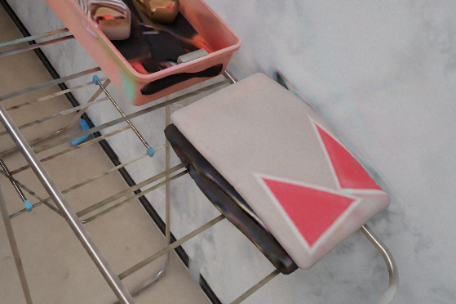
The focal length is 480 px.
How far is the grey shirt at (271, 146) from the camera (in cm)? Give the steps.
Actual size ≈ 34.6 cm
Edge pixels: (221, 89), (349, 236)
Apparent size = √((349 - 221)² + (236 - 89)²) = 195 px
Distance = focal length × actual size / apparent size = 480 × 34.6 / 195 = 85.2 cm
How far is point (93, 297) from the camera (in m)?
1.511
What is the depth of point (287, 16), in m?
0.958
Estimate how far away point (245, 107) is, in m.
0.889
